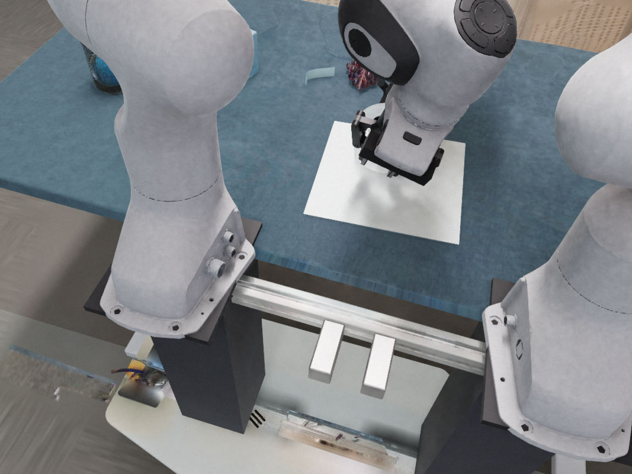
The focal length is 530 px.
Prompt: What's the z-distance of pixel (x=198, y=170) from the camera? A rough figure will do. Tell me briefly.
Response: Somewhere near 58 centimetres.

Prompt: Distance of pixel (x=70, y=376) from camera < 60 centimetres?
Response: no

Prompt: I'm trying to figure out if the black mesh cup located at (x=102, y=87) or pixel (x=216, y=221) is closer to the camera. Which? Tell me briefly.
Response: That would be pixel (x=216, y=221).

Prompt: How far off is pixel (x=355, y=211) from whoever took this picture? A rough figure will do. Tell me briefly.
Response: Approximately 79 centimetres.

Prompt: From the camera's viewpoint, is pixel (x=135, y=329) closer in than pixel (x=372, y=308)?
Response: yes

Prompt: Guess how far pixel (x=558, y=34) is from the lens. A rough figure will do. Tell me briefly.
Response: That's 170 centimetres.

